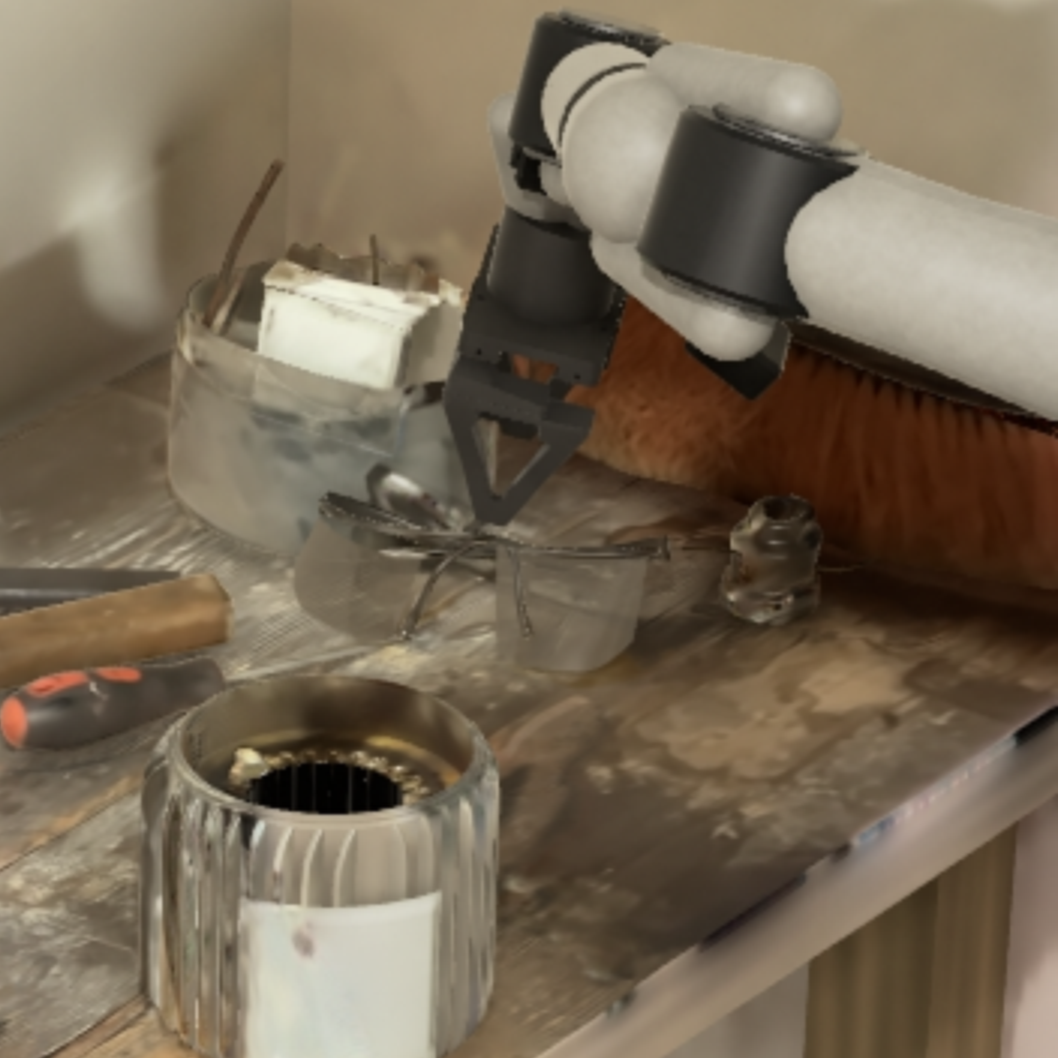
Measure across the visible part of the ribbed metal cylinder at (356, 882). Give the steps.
Actual size ≈ 15.0 cm
Endpoints: (138, 882), (495, 882)
Apparent size = 495 - 138 = 357 px
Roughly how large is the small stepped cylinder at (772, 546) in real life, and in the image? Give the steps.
Actual size ≈ 6.0 cm
Endpoints: (768, 622), (775, 496)
Apparent size = √((775 - 768)² + (622 - 496)²) = 126 px
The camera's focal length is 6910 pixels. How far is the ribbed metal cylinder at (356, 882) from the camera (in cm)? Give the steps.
Distance from the camera = focal length · actual size / apparent size = 6910 · 15.0 / 357 = 290.3 cm
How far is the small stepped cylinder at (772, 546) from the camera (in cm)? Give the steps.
Distance from the camera = focal length · actual size / apparent size = 6910 · 6.0 / 126 = 329.0 cm
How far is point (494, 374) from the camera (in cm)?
307.8
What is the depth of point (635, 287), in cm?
273.2
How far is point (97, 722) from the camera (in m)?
3.115
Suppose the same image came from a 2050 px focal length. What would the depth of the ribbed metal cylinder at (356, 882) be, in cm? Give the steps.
Distance from the camera = focal length · actual size / apparent size = 2050 · 15.0 / 357 = 86.1 cm
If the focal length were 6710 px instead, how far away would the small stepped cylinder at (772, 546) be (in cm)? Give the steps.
Distance from the camera = focal length · actual size / apparent size = 6710 · 6.0 / 126 = 319.5 cm
